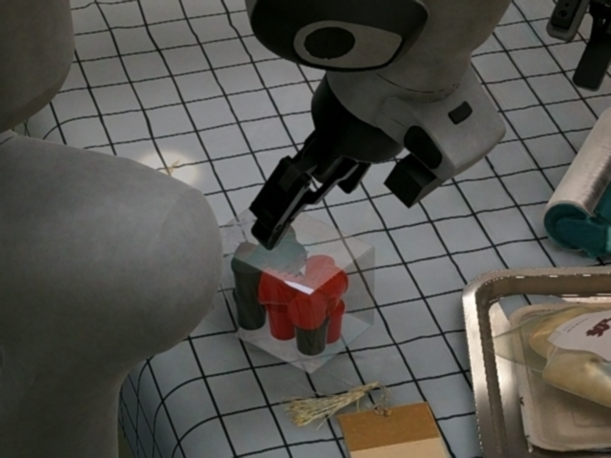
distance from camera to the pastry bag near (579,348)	1.68 metres
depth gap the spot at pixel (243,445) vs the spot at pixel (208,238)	0.42 metres
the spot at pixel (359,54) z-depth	1.47 metres
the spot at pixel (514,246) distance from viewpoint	1.86 metres
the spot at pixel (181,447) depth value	1.70 metres
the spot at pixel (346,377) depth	1.73 metres
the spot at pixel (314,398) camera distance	1.71 metres
